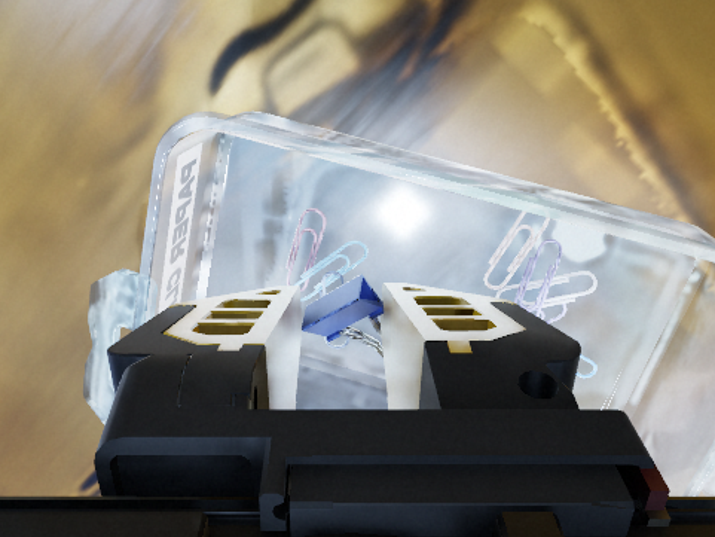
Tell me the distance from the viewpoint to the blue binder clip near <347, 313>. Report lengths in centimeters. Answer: 16.6 centimeters
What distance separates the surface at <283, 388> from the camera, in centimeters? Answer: 13.6 centimeters
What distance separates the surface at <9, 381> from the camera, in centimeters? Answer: 24.1 centimeters
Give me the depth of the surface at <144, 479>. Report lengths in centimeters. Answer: 9.1 centimeters
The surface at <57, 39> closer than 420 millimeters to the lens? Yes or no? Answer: yes
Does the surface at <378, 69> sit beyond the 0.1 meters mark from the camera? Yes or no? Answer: yes
